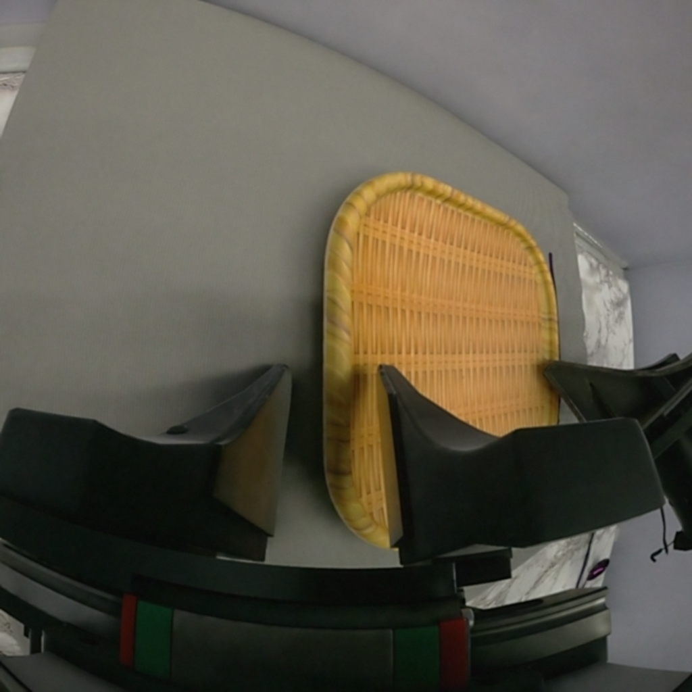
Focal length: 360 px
**Question:** I'd like to know how much farther the surface at (641, 343) is than the surface at (215, 514) from where the camera is.
A) 446 mm
B) 294 mm
**Answer:** A

**Question:** Tell me the distance from the viewpoint to the surface at (614, 624).
A) 442 mm
B) 225 mm
C) 58 mm
D) 114 mm
**Answer:** A

**Question:** the depth at the surface at (628, 347)?
A) 468 mm
B) 732 mm
**Answer:** A

**Question:** Which lies at the greater depth: the surface at (553, 253) or the surface at (117, 41)?
A) the surface at (553, 253)
B) the surface at (117, 41)
**Answer:** A

